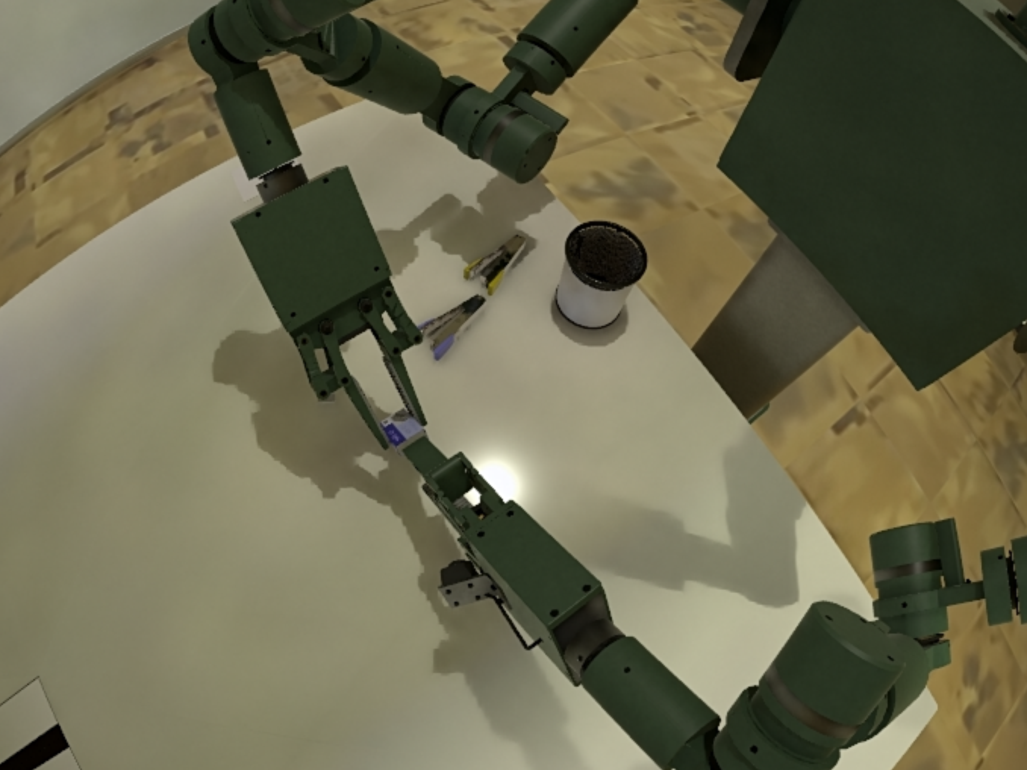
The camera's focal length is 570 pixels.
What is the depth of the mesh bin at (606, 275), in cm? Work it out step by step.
Actual size ≈ 12.9 cm
Edge pixels: (571, 324), (620, 225)
Apparent size = √((620 - 571)² + (324 - 225)²) = 110 px
Depth = focal length × actual size / apparent size = 570 × 12.9 / 110 = 66.8 cm
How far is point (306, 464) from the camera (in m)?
0.56
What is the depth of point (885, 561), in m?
0.44
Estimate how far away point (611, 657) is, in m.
0.30
